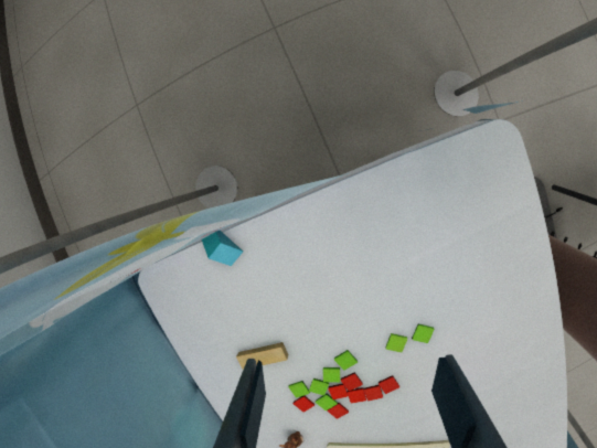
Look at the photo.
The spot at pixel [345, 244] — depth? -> 44.8 centimeters.
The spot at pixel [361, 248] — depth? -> 44.7 centimeters.
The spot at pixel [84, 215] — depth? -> 135.4 centimeters.
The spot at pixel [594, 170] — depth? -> 99.9 centimeters.
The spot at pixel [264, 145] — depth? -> 117.7 centimeters.
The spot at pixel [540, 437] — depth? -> 47.3 centimeters.
